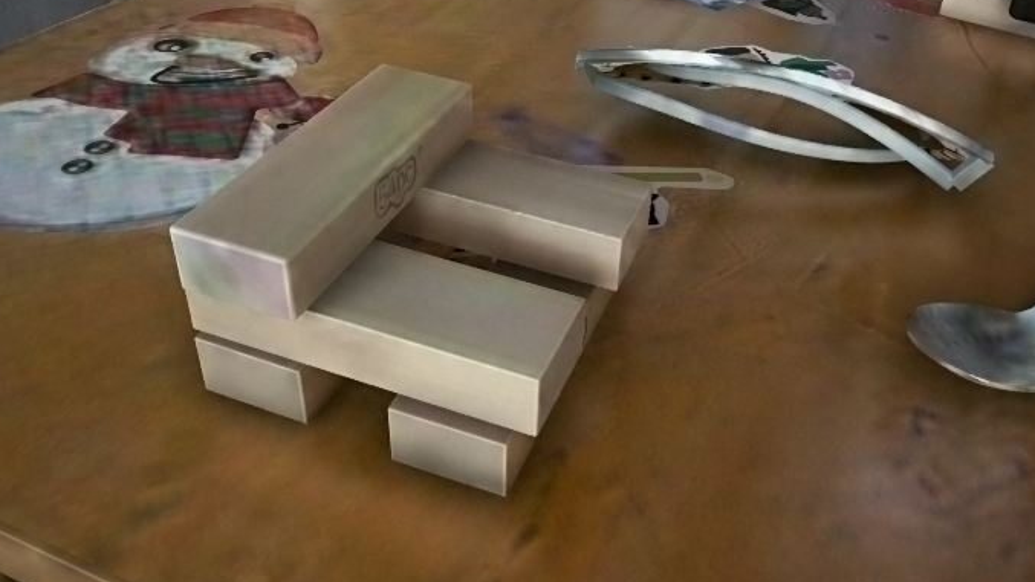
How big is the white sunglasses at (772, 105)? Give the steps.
Real size: about 12.4 cm
Edges: (576, 56), (993, 161)
Size in pixels = sqrt((993 - 576)^2 + (161 - 56)^2) = 430 px
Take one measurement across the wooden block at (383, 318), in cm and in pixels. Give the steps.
Real size: about 2.8 cm
Edges: (363, 383), (406, 249)
Size in pixels = sqrt((406 - 363)^2 + (383 - 249)^2) = 141 px
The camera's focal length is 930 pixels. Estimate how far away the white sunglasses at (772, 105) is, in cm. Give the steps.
Distance from the camera = focal length * real size / size in pixels = 930 * 12.4 / 430 = 26.8 cm
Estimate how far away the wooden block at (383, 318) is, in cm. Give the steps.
Distance from the camera = focal length * real size / size in pixels = 930 * 2.8 / 141 = 18.5 cm
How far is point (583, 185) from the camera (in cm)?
21.8
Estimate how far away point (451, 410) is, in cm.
17.6
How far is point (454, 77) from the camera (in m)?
0.32
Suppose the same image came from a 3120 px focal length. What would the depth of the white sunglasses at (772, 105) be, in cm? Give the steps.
Distance from the camera = focal length * real size / size in pixels = 3120 * 12.4 / 430 = 90.0 cm
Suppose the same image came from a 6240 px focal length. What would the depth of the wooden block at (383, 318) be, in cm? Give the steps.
Distance from the camera = focal length * real size / size in pixels = 6240 * 2.8 / 141 = 123.9 cm
